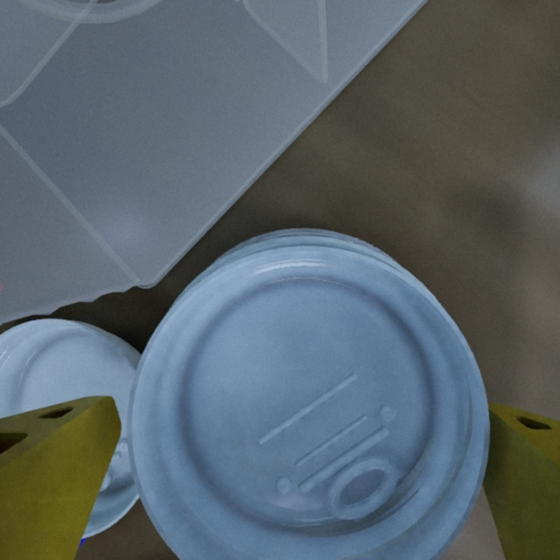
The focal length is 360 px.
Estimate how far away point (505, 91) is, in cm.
12.7
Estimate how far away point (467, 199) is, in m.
0.130
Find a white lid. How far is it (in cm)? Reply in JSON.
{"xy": [234, 419], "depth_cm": 9.9}
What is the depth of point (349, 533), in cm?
9.7
